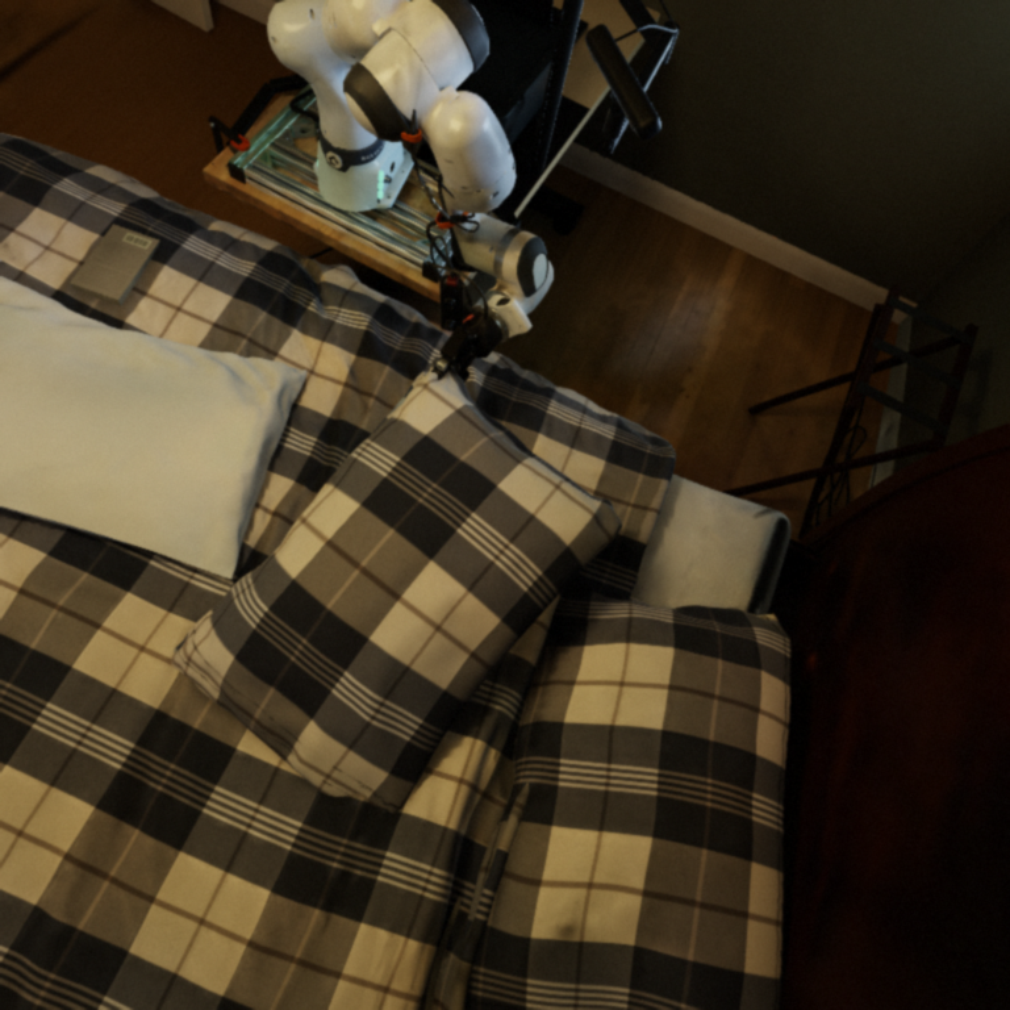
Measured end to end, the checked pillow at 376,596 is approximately sixty-four centimetres.
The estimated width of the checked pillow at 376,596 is forty centimetres.
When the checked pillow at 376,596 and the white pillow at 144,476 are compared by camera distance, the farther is the white pillow.
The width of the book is eleven centimetres.
